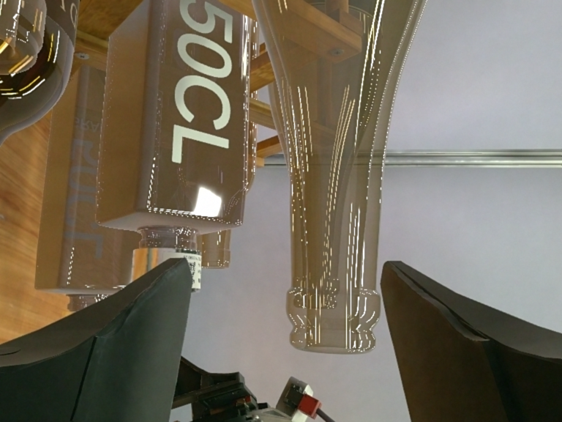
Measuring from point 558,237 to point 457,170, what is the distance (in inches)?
9.10

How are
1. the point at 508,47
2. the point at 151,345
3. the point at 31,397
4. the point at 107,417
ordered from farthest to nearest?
1. the point at 508,47
2. the point at 151,345
3. the point at 107,417
4. the point at 31,397

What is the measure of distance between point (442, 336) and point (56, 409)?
71 mm

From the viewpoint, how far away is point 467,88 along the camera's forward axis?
79.7 cm

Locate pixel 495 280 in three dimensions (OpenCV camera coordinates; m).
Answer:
(0.408, 0.132, 0.904)

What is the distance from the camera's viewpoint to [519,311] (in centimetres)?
87.9

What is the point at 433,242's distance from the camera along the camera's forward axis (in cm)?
93.7

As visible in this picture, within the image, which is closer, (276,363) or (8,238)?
(8,238)

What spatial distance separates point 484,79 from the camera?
2.543 feet

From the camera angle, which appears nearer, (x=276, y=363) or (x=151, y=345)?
(x=151, y=345)

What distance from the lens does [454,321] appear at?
93 millimetres

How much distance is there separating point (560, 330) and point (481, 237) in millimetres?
215

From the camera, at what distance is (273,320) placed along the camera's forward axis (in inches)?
34.97

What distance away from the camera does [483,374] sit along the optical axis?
79 mm

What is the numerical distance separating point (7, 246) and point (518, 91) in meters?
0.790

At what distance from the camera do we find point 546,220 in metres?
0.947

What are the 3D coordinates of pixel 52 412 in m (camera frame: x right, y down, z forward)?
(-0.033, 0.029, 0.068)

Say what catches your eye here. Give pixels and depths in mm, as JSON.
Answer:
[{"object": "clear wine bottle", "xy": [341, 172], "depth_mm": 153}]
